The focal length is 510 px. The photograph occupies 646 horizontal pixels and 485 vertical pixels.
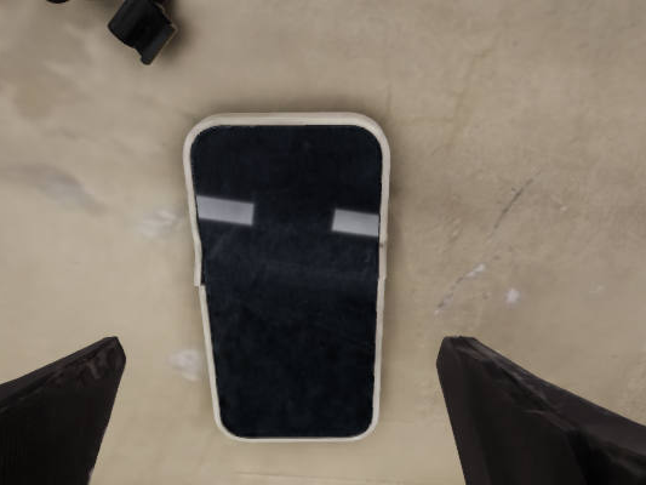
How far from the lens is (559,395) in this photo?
0.098m

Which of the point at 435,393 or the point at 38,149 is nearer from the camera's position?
the point at 38,149

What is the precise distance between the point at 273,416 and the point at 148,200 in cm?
11.1

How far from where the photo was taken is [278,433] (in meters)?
0.239

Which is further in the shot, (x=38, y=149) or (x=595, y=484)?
(x=38, y=149)

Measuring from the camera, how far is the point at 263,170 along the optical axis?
0.618ft

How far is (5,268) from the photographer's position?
0.219 meters

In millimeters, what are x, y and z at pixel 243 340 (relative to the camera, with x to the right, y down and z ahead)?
(-34, 42, 219)

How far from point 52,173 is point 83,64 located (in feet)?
0.148

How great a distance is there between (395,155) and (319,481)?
0.175 metres

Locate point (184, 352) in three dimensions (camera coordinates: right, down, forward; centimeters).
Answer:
(-6.3, 5.0, 23.6)

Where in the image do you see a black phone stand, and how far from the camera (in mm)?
(158, 29), 172 mm

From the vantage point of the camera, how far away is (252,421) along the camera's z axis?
9.31 inches

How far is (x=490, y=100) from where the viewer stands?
0.193 m

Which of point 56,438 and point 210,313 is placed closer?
point 56,438

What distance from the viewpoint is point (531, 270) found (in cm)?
22.1

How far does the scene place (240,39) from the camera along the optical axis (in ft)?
0.604

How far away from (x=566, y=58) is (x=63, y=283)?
0.221m
